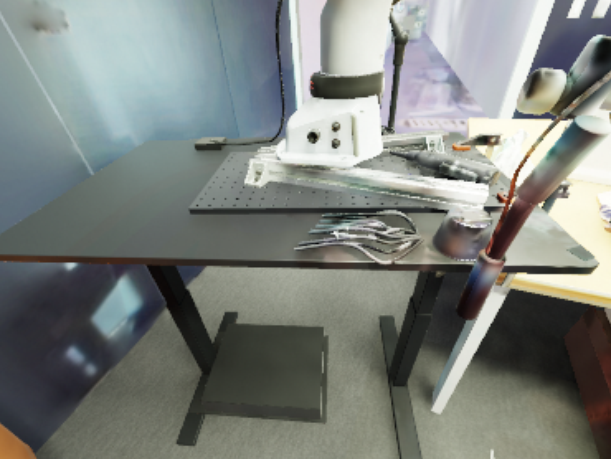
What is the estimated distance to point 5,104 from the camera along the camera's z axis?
2.840ft

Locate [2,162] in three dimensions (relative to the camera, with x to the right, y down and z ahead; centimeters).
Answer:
(-91.4, -19.3, 86.3)

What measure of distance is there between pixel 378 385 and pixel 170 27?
185.0 centimetres

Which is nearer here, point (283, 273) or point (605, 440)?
point (605, 440)

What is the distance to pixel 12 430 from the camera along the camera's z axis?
91.3 cm

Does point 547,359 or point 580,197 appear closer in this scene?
point 580,197

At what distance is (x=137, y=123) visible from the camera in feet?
4.200

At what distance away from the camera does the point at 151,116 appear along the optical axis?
1.341m

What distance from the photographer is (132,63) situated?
1237mm

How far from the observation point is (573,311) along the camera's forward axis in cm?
138.4

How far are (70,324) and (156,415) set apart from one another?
0.498 meters

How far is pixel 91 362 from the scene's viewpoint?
3.811 feet

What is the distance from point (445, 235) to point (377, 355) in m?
1.010

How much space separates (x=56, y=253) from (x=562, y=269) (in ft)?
2.572

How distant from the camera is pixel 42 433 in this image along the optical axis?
0.999m

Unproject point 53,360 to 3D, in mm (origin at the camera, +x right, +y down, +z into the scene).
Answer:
(-965, 510, 1023)

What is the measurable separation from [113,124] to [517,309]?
203.0 cm

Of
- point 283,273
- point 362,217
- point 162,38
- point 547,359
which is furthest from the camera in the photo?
point 283,273

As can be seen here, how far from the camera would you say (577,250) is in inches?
16.48

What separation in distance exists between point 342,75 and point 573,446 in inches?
54.56

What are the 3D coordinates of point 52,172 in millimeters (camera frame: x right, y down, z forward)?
(-874, -186, 986)

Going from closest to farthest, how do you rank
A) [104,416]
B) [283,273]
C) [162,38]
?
[104,416] < [162,38] < [283,273]

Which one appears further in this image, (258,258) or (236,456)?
(236,456)
